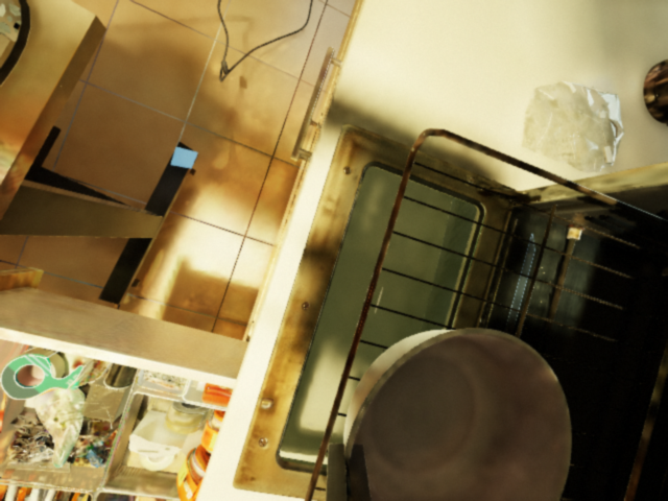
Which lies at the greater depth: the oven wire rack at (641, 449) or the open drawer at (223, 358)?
The open drawer.
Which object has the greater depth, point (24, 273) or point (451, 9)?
Point (24, 273).
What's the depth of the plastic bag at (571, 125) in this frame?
39.7 centimeters.
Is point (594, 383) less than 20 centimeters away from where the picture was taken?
Nope.
